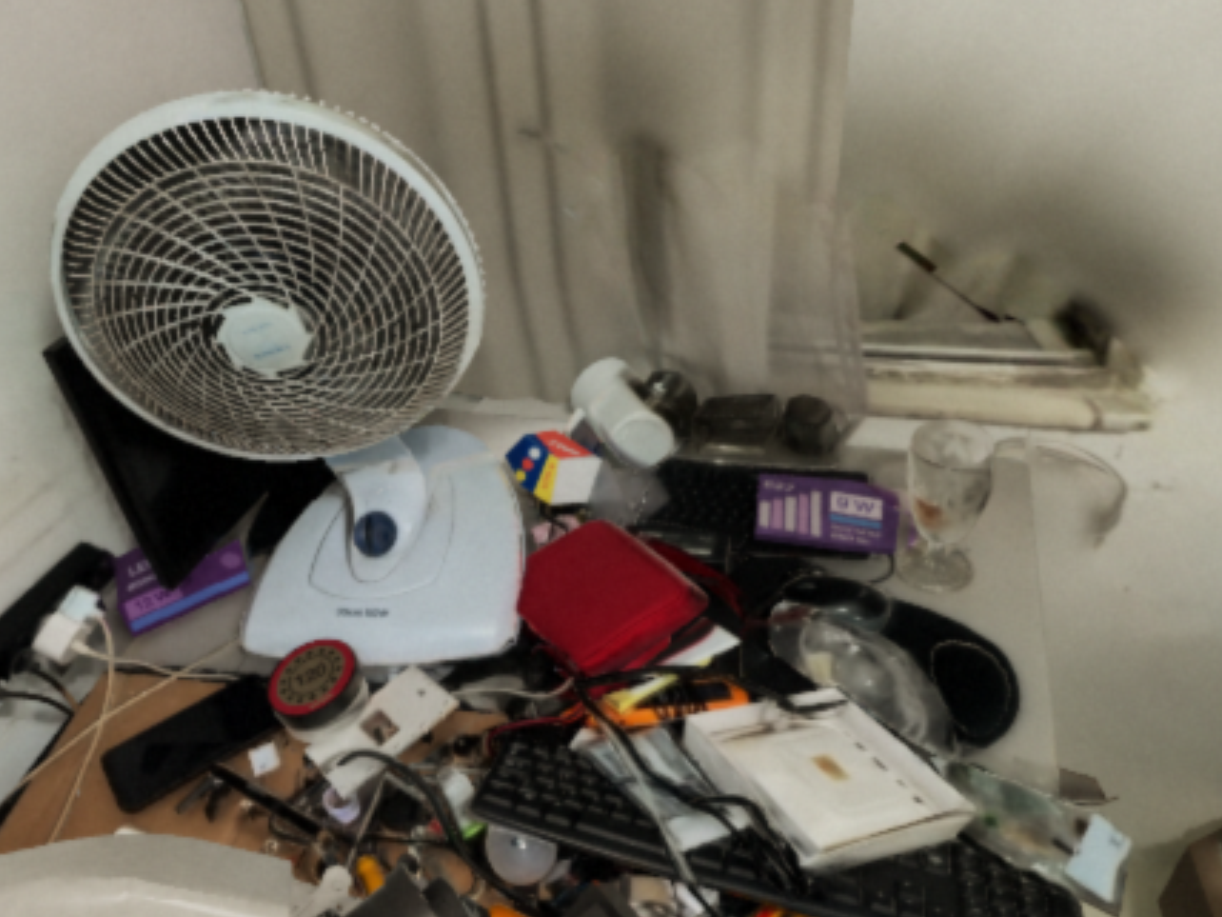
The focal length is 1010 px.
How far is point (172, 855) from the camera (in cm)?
40.8
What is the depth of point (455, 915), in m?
0.405
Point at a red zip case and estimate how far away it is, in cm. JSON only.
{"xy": [561, 598], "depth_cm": 91.7}
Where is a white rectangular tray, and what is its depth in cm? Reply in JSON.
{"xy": [846, 769], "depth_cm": 78.4}
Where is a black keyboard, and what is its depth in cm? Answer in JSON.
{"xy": [966, 884], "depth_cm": 69.5}
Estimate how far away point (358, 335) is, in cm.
88.7
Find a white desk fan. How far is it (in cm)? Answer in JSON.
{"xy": [284, 315], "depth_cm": 74.3}
